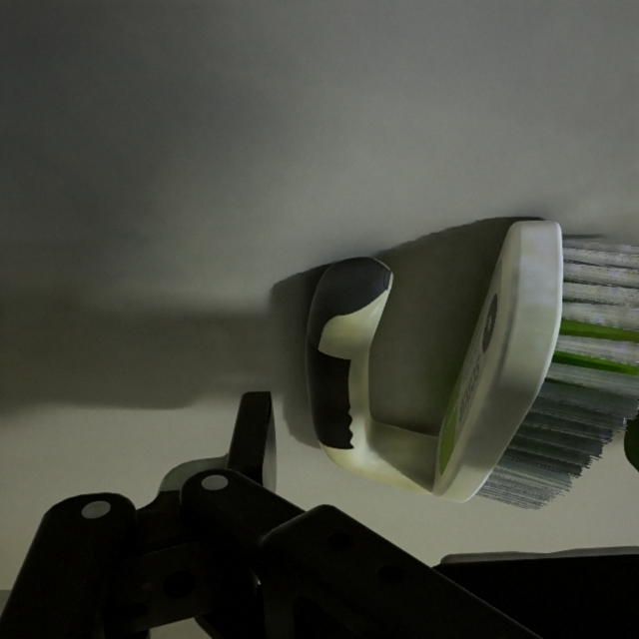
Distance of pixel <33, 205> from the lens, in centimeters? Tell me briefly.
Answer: Pixel <33, 205> lies at roughly 12.0 centimeters from the camera.
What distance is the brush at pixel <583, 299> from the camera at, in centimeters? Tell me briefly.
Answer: Seen from the camera, the brush at pixel <583, 299> lies at a depth of 11.8 centimeters.
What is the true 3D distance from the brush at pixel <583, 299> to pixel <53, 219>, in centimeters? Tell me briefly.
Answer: The 3D distance between the brush at pixel <583, 299> and pixel <53, 219> comes to 9.9 centimeters.
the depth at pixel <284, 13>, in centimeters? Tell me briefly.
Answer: From the lens, pixel <284, 13> is about 9.3 centimeters away.
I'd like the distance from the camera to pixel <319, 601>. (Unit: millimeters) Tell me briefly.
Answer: Relative to the camera, pixel <319, 601> sits at a depth of 82 millimeters.
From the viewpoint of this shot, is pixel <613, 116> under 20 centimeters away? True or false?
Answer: true
